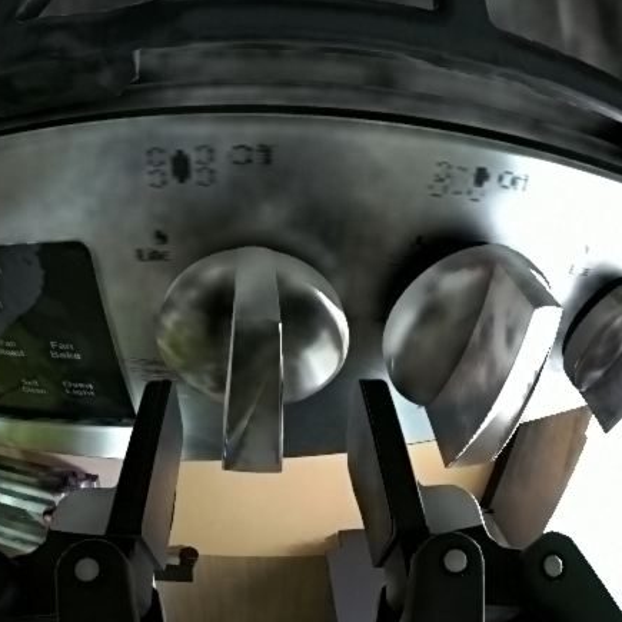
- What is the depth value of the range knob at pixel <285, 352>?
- 0.103 m
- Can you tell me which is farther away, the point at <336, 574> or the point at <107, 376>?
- the point at <336, 574>
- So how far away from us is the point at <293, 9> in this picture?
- 0.068 m
